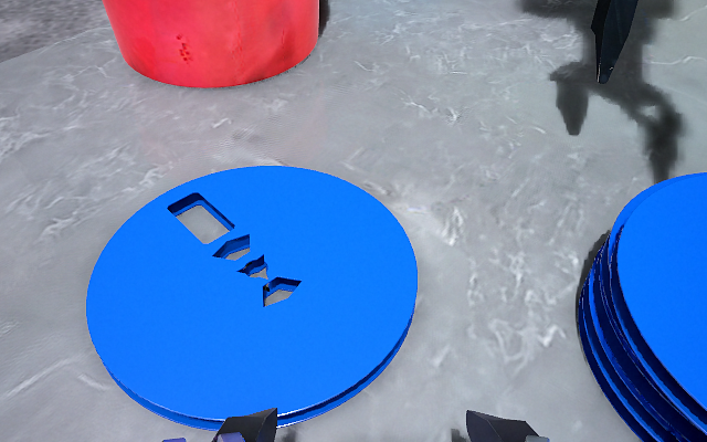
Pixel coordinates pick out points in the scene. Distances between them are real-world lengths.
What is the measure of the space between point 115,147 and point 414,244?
0.742ft

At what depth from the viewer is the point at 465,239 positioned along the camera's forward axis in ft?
1.178

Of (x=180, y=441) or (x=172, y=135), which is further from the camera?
(x=172, y=135)

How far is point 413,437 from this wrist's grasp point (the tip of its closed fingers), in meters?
0.057

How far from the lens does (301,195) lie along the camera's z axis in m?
0.367

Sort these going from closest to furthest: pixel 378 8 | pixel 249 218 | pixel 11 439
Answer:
pixel 11 439 < pixel 249 218 < pixel 378 8

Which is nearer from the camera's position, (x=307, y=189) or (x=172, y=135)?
(x=307, y=189)

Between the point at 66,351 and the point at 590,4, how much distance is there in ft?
1.835

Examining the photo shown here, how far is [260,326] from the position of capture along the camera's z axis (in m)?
0.297

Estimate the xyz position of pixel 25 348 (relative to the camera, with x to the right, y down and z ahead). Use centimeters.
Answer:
(-16.7, 6.5, 30.1)

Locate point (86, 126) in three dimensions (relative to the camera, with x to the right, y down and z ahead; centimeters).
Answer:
(-19.8, -7.0, 43.7)

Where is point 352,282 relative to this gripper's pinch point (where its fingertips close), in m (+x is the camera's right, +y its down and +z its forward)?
(-0.007, -0.040, 0.094)

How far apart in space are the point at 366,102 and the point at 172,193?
17.4 centimetres

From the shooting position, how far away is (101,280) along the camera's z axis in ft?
1.041

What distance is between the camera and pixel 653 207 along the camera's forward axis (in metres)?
0.293

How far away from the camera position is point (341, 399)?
0.281 m

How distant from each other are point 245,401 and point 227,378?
0.61 inches

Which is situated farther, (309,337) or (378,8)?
(378,8)

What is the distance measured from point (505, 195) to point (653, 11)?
1.102 ft

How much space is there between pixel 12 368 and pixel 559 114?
0.397 meters

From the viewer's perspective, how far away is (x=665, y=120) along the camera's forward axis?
450 mm

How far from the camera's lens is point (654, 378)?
0.237 m

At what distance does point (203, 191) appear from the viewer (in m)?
0.369

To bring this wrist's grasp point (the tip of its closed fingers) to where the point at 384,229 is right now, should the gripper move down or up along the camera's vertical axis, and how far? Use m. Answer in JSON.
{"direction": "up", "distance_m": 0.068}

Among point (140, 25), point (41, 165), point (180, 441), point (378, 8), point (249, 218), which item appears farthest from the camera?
point (378, 8)

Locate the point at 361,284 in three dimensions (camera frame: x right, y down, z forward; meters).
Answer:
(0.004, 0.034, 0.317)

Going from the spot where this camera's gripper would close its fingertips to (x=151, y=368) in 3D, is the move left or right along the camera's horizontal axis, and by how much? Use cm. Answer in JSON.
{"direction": "left", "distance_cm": 10.2}
